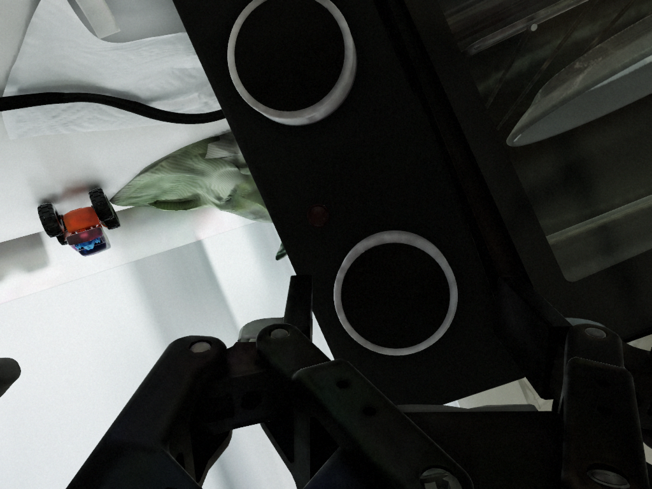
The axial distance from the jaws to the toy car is 8.9 inches.
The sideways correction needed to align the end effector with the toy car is 8.4 inches left.
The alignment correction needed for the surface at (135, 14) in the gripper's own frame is 4.3 inches left and 3.9 inches up.
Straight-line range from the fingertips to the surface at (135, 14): 6.7 inches.
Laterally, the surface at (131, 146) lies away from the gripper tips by 6.4 inches left.
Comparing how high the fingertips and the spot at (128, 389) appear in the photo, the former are higher.
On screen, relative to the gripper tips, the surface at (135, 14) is higher.
